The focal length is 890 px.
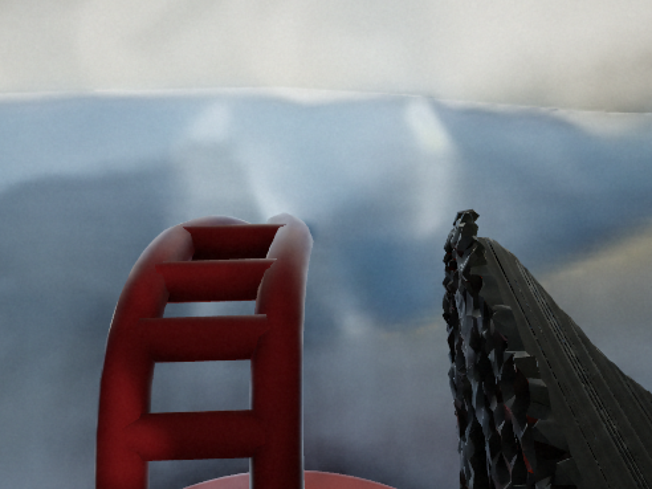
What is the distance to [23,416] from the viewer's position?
18.0 cm

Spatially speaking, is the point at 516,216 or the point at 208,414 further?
the point at 516,216

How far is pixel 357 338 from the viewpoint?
0.571 ft

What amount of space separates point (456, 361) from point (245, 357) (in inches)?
0.92

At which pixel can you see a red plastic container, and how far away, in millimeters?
(175,268), 106 millimeters

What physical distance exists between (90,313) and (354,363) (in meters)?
0.05

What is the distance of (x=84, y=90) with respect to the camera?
174 millimetres

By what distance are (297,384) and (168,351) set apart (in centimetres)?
1.4

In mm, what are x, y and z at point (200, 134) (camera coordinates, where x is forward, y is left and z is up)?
(169, 24, 21)

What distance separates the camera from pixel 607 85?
168mm

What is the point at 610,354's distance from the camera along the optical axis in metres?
0.17

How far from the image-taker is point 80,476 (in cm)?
18.3

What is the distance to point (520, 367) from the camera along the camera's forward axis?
0.219 feet

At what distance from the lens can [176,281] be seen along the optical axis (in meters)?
0.10

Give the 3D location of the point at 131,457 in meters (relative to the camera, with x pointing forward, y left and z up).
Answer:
(0.091, 0.020, -0.022)

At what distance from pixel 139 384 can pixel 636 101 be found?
0.12 meters

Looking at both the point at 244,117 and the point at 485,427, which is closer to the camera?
the point at 485,427

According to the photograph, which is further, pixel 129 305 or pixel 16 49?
pixel 16 49
